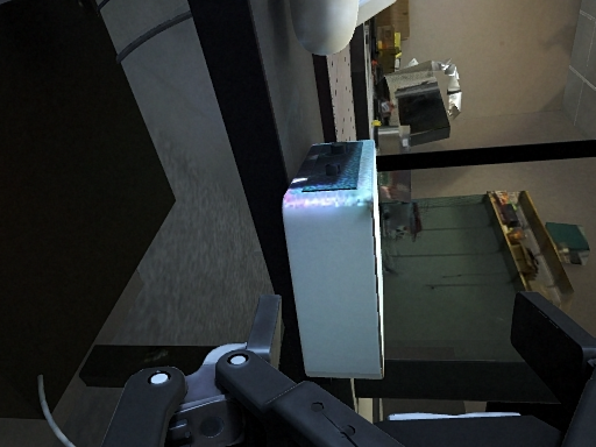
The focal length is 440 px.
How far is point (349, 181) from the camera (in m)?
0.220
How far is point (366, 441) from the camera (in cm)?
8.0
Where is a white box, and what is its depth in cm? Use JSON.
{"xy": [335, 326], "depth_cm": 23.0}
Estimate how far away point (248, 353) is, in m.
0.115
